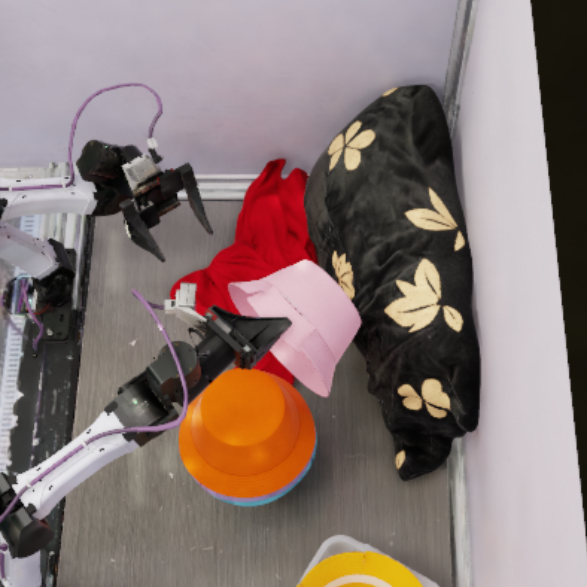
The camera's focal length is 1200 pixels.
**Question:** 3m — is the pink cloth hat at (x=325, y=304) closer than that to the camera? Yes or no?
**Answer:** Yes.

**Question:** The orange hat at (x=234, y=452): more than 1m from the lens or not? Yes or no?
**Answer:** Yes.

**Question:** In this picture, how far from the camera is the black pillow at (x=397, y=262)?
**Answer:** 2.09m.

